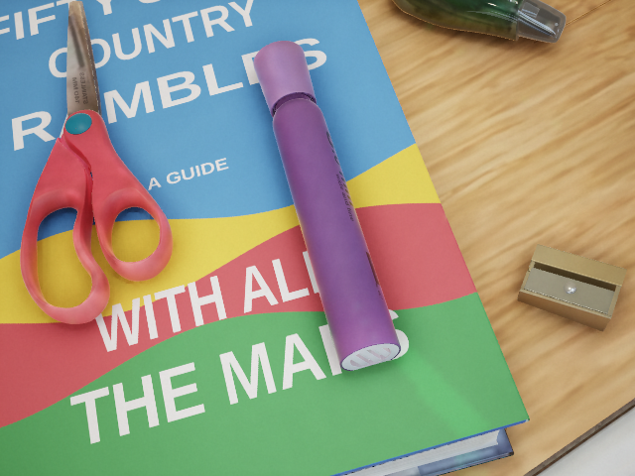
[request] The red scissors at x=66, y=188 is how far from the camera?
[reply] around 0.262 m
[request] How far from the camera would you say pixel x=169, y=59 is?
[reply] around 0.297 m
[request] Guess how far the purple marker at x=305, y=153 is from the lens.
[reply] around 0.251 m
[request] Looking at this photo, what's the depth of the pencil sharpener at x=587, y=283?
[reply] around 0.269 m
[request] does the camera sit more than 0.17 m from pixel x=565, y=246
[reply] yes
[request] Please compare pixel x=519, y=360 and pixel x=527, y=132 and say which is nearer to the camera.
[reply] pixel x=519, y=360
